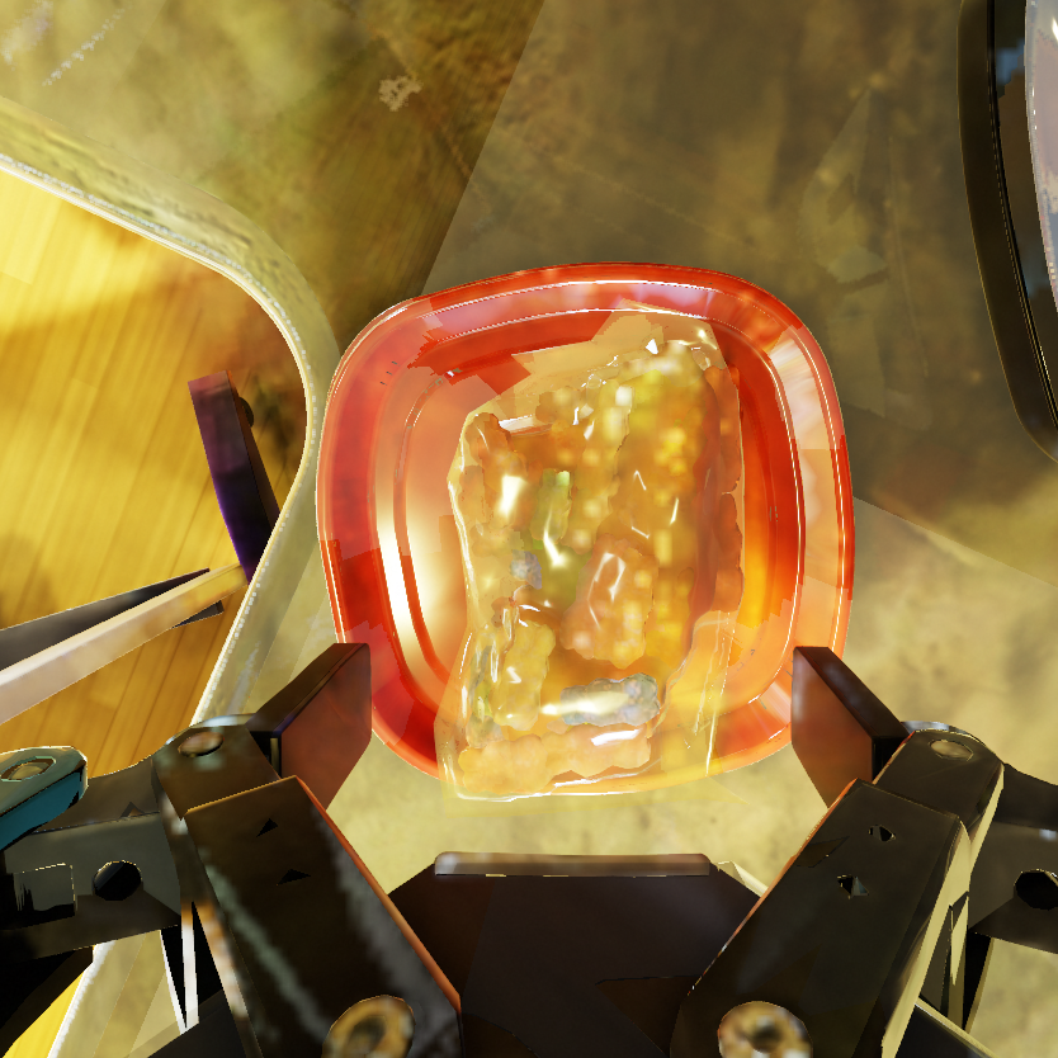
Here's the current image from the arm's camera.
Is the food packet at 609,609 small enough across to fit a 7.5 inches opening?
yep
